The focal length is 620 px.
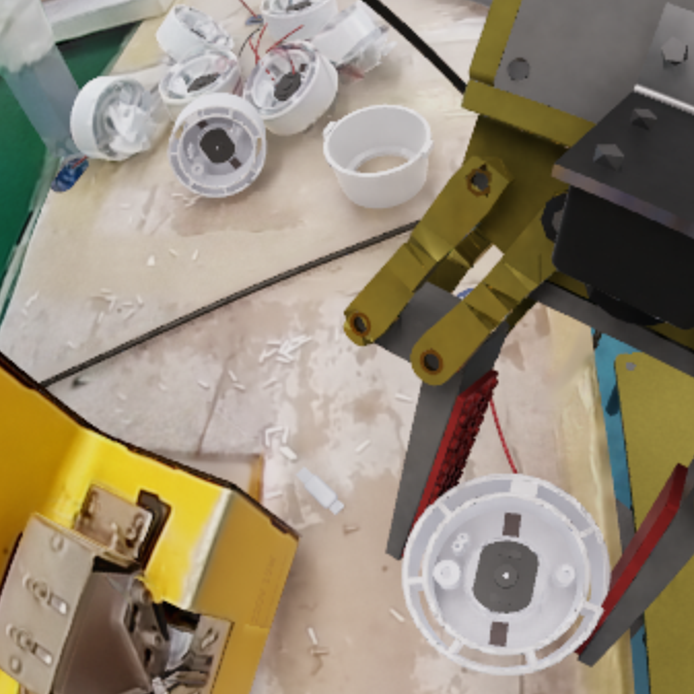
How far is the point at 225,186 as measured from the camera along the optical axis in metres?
0.328

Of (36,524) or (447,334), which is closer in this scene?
(447,334)

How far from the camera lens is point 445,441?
14.6 cm

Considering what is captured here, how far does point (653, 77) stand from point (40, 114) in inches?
15.74

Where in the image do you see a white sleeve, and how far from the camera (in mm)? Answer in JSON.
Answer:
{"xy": [390, 139], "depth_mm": 324}

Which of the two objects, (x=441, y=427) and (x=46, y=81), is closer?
(x=441, y=427)

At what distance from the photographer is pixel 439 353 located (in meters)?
0.133

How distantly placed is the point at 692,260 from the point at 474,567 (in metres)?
0.113

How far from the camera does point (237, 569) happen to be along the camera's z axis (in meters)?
0.184

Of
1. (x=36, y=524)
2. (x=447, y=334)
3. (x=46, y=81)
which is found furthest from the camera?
(x=46, y=81)

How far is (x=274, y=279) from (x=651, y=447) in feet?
1.767

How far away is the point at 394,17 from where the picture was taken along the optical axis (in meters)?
0.230

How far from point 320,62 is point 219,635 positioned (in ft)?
0.928

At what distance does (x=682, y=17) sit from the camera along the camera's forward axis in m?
0.081

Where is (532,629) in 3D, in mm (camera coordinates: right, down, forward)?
(47, 76, 148)

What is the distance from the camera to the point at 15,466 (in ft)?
0.514

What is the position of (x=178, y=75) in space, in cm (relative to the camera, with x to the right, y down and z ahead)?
(-11.8, -17.4, 37.1)

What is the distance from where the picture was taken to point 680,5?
0.082 meters

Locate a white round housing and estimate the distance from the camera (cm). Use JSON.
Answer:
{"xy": [209, 33], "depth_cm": 41.0}
